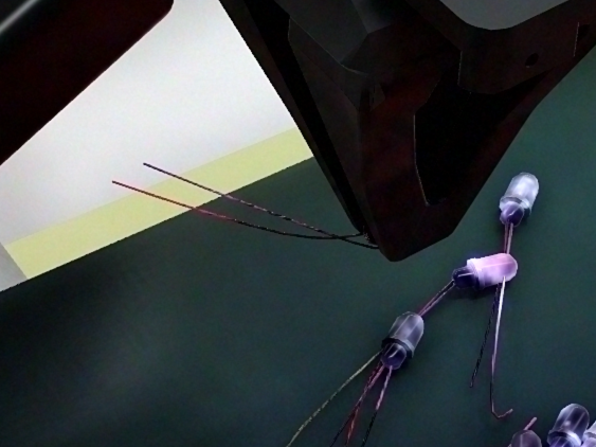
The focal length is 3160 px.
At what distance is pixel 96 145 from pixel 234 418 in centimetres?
101.9

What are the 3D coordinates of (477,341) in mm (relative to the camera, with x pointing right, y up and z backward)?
(37, -25, -657)

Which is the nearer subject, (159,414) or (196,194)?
(159,414)

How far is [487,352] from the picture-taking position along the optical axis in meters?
0.66

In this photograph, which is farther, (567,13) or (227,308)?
(227,308)

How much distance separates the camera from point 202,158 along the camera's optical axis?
165.0 cm

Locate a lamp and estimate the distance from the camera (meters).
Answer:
(522, 197), 0.674 meters

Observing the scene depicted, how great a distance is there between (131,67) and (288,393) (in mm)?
1055

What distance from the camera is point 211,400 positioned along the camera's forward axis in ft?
2.12

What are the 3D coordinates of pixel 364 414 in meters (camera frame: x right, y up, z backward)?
(0.014, -0.039, -0.644)

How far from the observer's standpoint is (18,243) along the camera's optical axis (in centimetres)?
160.8

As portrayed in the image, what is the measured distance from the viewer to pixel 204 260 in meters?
0.67

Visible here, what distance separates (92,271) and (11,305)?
0.063 feet

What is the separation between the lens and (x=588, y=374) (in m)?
0.65

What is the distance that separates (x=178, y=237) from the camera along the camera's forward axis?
673mm

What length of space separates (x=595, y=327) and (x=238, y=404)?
0.08m

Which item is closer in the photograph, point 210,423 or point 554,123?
point 210,423

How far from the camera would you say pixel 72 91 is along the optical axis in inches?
18.01
